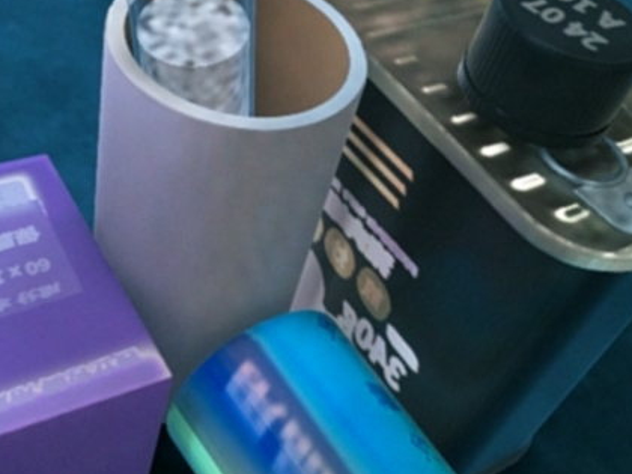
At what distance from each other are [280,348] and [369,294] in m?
0.027

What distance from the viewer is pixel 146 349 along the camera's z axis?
0.576ft

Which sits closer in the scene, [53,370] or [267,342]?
[53,370]

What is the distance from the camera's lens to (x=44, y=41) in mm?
304

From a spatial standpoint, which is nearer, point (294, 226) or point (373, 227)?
point (294, 226)

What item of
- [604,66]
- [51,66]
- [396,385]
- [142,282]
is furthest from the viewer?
[51,66]

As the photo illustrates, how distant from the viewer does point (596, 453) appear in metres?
0.245

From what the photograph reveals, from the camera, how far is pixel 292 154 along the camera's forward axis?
0.157 m

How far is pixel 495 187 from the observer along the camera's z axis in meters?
0.162

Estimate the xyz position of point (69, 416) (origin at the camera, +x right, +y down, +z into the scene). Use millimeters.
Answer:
(-44, 32, 163)

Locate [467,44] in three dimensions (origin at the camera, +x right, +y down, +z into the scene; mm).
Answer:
(32, -40, 199)

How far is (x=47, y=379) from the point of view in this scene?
0.543ft

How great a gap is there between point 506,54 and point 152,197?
6.8 cm

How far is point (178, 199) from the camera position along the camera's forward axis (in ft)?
0.533

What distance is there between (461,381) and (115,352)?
0.228 ft

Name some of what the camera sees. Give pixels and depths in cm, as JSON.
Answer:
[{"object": "long blue roll", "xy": [321, 425], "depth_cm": 17.7}]

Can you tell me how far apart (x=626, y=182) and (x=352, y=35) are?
0.058 m

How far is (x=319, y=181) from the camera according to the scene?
0.557 feet
